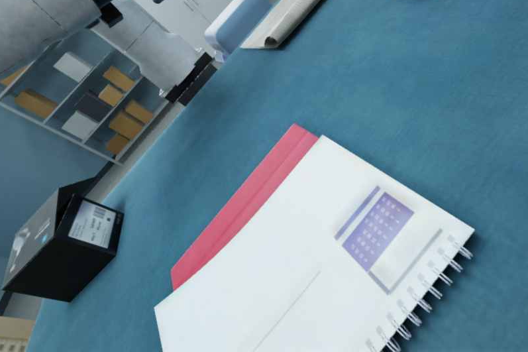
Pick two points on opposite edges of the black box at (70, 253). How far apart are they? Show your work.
Physical span ≈ 14.2 cm
Edge pixels: (32, 215), (95, 277)
Span in the image = √((95 − 32)² + (277 − 215)²) = 88 px
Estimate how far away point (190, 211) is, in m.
0.357
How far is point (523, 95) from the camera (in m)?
0.177
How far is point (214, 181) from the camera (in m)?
0.363
